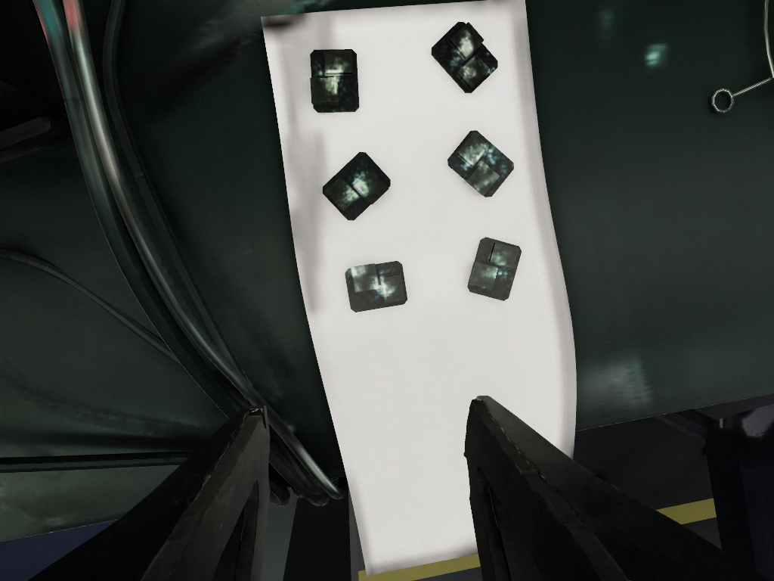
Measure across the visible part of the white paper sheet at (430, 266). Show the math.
Actual size ≈ 19.9 cm
Endpoints: (392, 6), (472, 554)
Size in the image = √((472 - 392)² + (554 - 6)²) = 554 px
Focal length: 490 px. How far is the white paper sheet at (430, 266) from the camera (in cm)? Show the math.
Depth = focal length · actual size / size in the image = 490 · 19.9 / 554 = 17.6 cm
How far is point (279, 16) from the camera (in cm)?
16.2
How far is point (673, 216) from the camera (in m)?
0.18
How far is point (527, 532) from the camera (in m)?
0.06
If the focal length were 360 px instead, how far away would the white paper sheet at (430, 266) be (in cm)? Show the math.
Depth = focal length · actual size / size in the image = 360 · 19.9 / 554 = 12.9 cm
